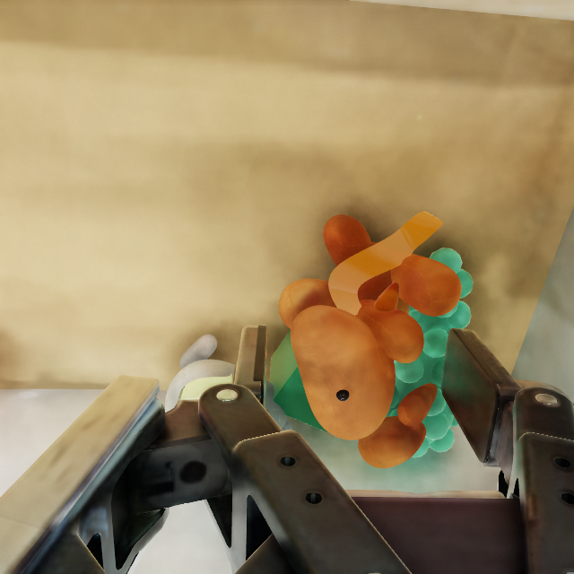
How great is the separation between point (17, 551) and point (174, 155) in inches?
5.21

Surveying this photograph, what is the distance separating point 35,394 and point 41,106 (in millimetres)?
116

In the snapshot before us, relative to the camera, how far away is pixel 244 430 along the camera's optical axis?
0.339ft

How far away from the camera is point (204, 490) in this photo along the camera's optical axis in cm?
11.5

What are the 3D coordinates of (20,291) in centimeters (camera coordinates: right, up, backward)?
(-9.9, -0.2, -20.6)

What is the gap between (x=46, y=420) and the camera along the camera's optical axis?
21.1cm

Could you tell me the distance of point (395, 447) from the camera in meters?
0.168

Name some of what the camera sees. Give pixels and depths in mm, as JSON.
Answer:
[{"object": "orange plush toy", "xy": [338, 321], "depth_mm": 147}]

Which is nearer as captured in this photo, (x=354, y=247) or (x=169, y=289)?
(x=354, y=247)

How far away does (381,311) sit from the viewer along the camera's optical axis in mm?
160

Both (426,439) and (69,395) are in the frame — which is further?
(69,395)

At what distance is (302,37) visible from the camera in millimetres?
159

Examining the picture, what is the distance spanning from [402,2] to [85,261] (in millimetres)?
134

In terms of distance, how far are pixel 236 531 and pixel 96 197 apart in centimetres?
12.7

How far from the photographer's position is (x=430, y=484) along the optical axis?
7.66 inches

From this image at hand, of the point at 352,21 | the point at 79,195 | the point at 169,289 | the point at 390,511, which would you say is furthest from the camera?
the point at 169,289

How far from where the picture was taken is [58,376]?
0.227m

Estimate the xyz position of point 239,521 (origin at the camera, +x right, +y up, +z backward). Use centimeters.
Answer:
(-0.8, -4.1, -9.8)
